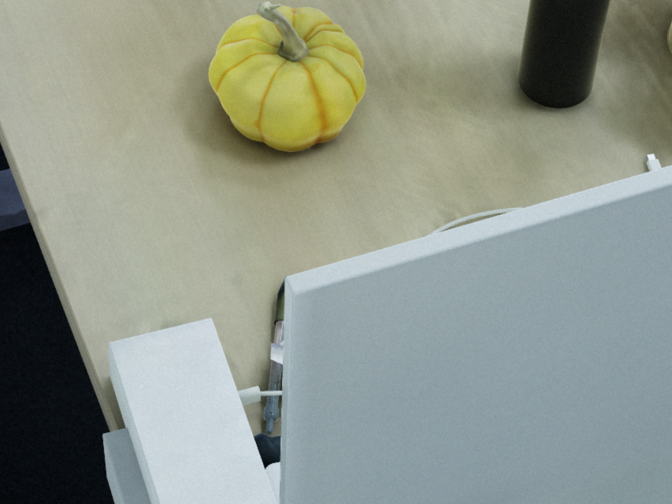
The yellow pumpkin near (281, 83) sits five feet from the camera.
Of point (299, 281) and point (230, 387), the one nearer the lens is point (299, 281).
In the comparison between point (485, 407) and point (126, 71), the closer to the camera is point (485, 407).
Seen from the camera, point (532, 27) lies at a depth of five feet.
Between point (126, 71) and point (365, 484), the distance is two feet.
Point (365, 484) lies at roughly four feet from the camera.
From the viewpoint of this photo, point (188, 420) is five feet away.
